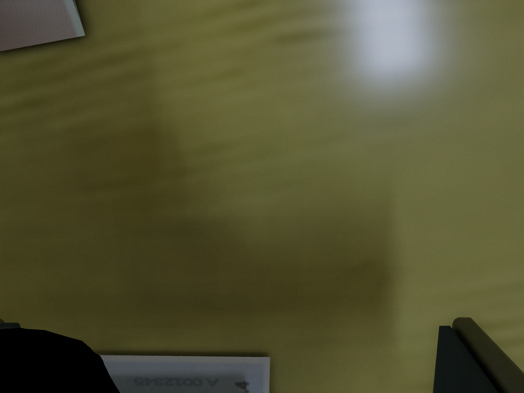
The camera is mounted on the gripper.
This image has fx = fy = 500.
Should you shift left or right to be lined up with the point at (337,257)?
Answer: It's right for the point at (337,257).
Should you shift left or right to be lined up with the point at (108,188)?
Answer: It's left for the point at (108,188).
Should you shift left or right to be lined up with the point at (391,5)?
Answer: It's right for the point at (391,5).
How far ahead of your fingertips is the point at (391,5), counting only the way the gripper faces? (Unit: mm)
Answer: Approximately 38 millimetres.
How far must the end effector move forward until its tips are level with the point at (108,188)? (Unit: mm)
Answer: 42 millimetres from the fingertips.
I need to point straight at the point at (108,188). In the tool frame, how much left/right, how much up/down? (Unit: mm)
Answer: The gripper should go 34 millimetres left and 26 millimetres up.
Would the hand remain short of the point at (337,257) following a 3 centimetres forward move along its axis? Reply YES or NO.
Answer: YES
